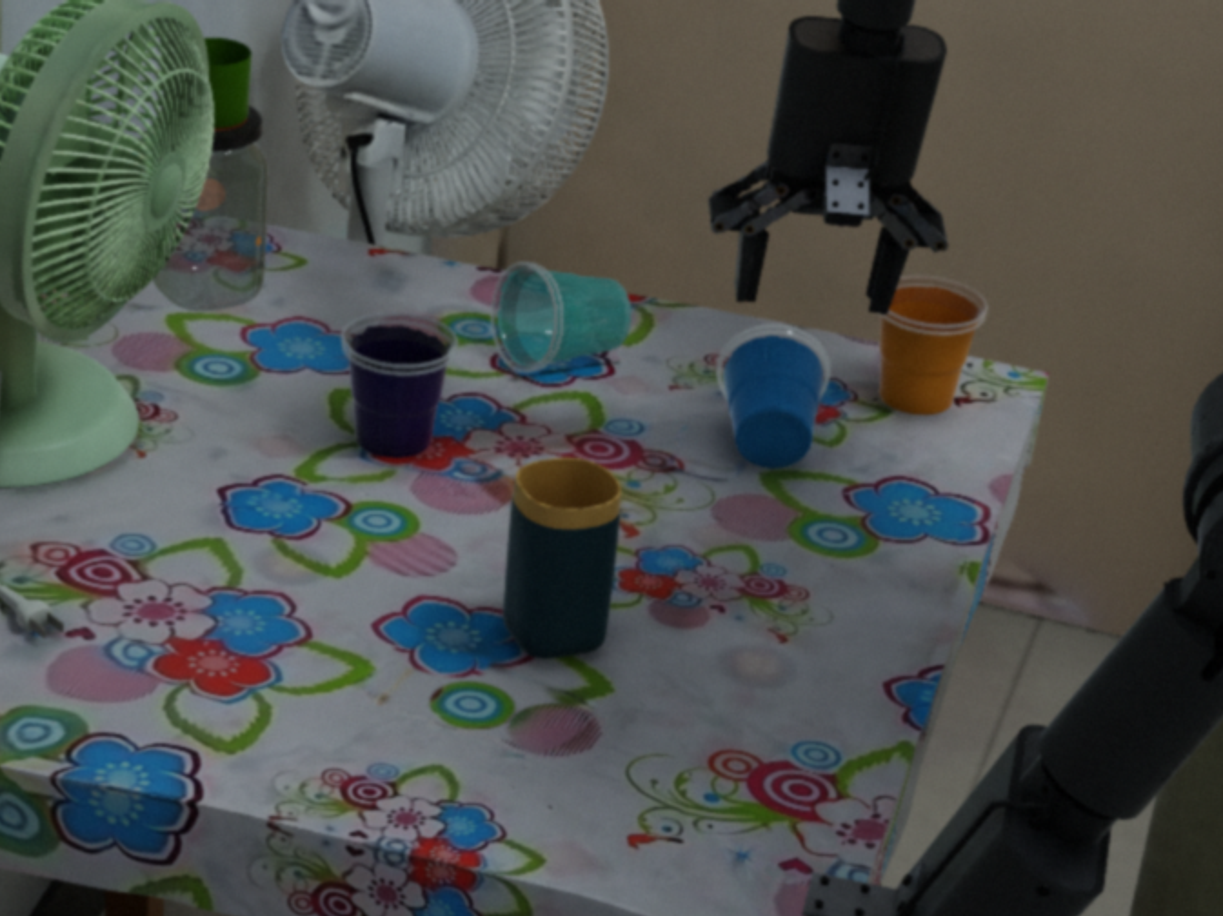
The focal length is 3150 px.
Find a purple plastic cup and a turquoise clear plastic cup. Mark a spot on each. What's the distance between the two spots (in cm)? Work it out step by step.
Purple plastic cup: at (411, 386), depth ≈ 208.4 cm
Turquoise clear plastic cup: at (573, 306), depth ≈ 220.8 cm
Difference in the image plane ≈ 13.1 cm
Depth difference = 220.8 − 208.4 = 12.4 cm
Straight-line distance = √(difference in the image plane² + depth difference²) = √(13.1² + 12.4²) = 18.0 cm
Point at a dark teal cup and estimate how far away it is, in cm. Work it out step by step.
Location: (576, 517)
Edges: (552, 657), (570, 458)
Apparent span = √((570 − 552)² + (657 − 458)²) = 200 px
Physical span ≈ 12.1 cm
Distance from the camera = focal length × physical span ÷ apparent span = 3150 × 12.1 ÷ 200 = 190.6 cm
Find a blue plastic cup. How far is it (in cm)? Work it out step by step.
Location: (773, 422)
Edges: (748, 461), (785, 325)
Apparent span = √((785 − 748)² + (461 − 325)²) = 141 px
Physical span ≈ 10.0 cm
Distance from the camera = focal length × physical span ÷ apparent span = 3150 × 10.0 ÷ 141 = 223.4 cm
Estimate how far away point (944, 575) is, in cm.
202.6
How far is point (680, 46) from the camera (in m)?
3.223
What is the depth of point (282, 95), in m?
2.987
